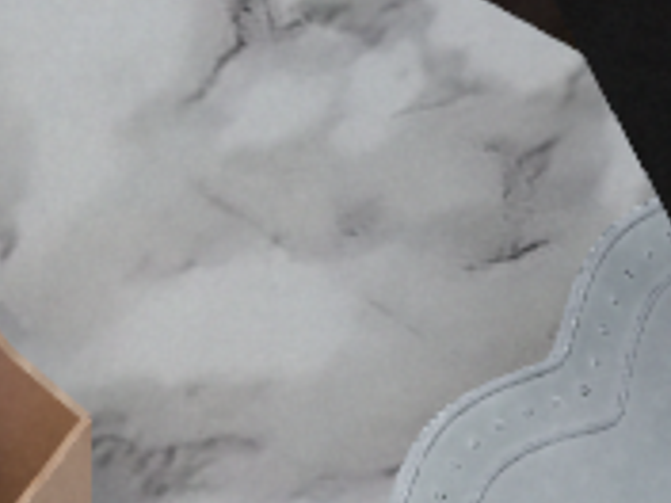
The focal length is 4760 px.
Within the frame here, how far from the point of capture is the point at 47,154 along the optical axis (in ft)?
2.832

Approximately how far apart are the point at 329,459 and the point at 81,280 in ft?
0.194

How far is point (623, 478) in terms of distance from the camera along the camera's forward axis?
48.7 centimetres

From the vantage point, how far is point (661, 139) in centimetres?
41.6

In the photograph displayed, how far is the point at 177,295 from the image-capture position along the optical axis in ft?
2.761

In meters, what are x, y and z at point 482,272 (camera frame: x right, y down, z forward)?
(0.026, 0.004, 0.848)

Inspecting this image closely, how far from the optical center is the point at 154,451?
0.818 metres

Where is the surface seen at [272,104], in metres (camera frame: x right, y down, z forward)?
(-0.012, -0.027, 0.874)

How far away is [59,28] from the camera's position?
0.885 meters

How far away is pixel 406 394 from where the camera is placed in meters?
0.828

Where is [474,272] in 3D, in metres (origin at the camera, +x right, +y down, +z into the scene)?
(0.025, 0.004, 0.848)

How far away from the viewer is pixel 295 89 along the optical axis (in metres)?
0.876

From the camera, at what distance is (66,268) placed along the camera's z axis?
84.5 centimetres
